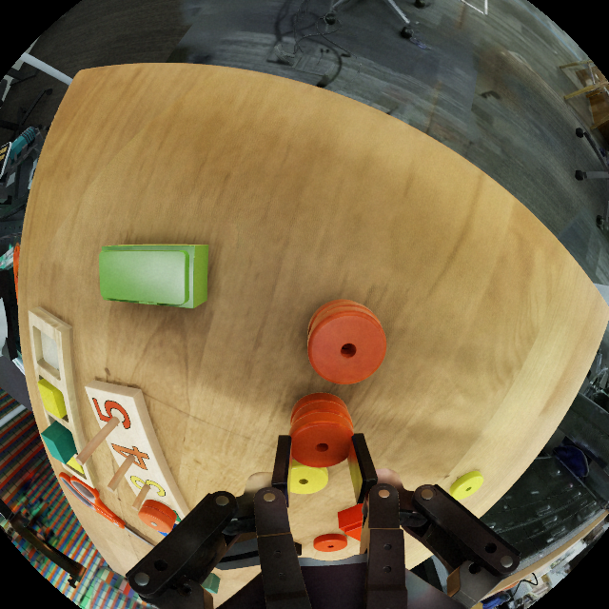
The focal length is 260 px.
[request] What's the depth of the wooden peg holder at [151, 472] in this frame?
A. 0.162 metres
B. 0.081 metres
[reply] A. 0.162 metres
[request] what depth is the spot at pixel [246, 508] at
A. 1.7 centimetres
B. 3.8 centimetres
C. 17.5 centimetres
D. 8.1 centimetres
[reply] D. 8.1 centimetres
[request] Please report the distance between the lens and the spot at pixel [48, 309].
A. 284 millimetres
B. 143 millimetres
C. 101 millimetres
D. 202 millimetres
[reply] B. 143 millimetres
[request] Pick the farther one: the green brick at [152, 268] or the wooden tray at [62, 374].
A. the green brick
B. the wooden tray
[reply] B. the wooden tray
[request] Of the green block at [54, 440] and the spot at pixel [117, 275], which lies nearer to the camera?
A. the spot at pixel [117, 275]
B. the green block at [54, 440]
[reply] A. the spot at pixel [117, 275]
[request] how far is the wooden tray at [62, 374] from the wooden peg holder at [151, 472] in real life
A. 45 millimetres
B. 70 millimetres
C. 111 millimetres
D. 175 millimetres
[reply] C. 111 millimetres
